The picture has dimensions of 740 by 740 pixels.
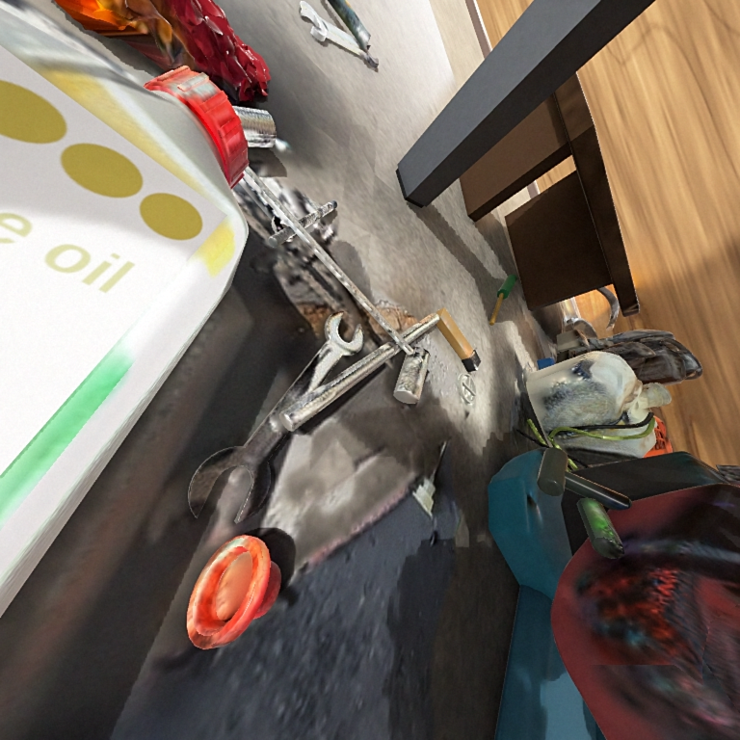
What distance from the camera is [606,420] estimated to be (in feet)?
1.176

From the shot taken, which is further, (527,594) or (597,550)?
(527,594)

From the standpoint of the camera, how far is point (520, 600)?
243 mm

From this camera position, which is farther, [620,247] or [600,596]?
[620,247]

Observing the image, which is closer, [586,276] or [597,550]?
[597,550]

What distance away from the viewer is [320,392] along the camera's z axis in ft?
0.437

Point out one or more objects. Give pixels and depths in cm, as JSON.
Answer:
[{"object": "open end spanner", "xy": [252, 450], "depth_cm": 11.4}, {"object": "small red plastic cap", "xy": [234, 595], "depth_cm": 9.0}, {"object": "low wooden seat", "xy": [560, 249], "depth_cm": 51.4}]

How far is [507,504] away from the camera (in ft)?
0.766

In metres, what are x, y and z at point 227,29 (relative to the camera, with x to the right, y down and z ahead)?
(-0.091, -0.218, 0.146)

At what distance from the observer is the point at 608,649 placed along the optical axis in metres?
0.119

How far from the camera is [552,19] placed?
167 mm

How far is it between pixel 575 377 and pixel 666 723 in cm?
35.6

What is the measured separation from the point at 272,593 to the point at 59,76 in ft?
0.583

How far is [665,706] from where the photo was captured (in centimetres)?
10.2

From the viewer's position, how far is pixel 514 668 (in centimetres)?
20.5

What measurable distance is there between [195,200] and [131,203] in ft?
0.055

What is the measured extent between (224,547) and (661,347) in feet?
2.879

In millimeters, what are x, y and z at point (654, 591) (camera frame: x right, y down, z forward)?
(157, 122, 126)
